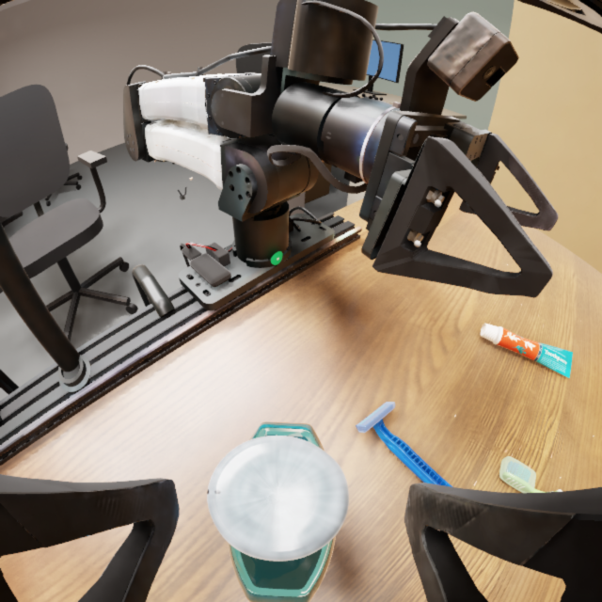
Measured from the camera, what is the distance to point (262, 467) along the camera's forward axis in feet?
0.195

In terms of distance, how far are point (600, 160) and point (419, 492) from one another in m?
0.724

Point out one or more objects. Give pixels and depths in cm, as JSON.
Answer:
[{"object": "blue razor", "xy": [397, 448], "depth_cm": 21.4}]

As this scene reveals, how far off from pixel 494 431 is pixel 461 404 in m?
0.045

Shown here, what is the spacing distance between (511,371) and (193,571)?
1.177ft

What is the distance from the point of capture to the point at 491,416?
240mm

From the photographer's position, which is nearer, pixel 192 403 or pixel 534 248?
pixel 534 248

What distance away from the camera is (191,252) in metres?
0.328

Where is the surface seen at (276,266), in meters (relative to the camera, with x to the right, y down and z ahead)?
(-0.028, -0.038, 0.334)

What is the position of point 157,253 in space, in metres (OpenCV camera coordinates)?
(-0.832, -0.276, 1.605)

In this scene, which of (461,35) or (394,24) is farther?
(394,24)

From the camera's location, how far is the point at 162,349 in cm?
27.7

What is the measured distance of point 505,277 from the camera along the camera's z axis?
0.109 m

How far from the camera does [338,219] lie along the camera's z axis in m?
0.435

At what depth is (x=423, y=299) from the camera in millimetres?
351

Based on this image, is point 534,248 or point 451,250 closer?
point 534,248

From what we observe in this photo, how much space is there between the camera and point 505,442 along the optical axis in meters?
0.219

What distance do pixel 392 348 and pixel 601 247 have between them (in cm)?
60.0
